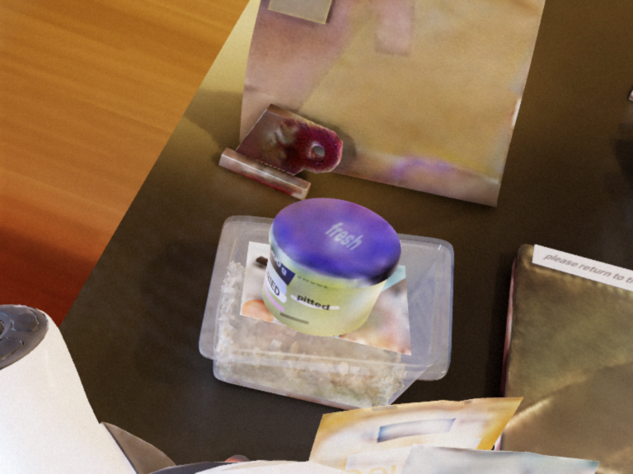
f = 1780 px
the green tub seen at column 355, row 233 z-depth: 4 ft
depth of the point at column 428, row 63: 5 ft
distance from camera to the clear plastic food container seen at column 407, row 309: 4 ft
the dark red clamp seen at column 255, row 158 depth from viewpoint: 5 ft
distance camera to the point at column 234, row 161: 5 ft
